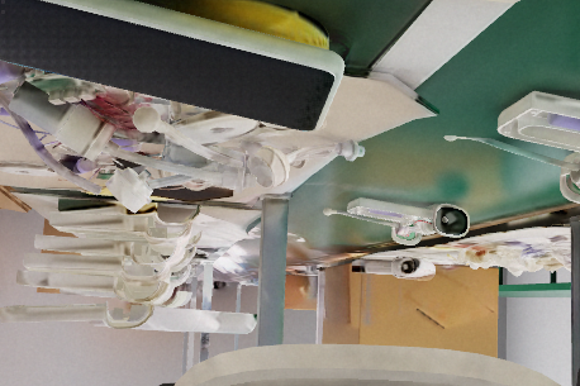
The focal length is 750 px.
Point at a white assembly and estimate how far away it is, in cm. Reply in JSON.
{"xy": [570, 124], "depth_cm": 55.8}
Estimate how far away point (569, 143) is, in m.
0.622
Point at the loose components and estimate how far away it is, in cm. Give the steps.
Pixel: (109, 112)
Opposite edges: (45, 131), (279, 185)
Apparent size = √((279 − 45)² + (185 − 131)²) = 240 px
Real size ≈ 15.0 cm
Depth = focal length × real size ÷ apparent size = 750 × 15.0 ÷ 240 = 46.9 cm
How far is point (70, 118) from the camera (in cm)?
44.6
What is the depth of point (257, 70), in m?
0.338
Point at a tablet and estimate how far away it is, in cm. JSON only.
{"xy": [79, 49], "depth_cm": 34.6}
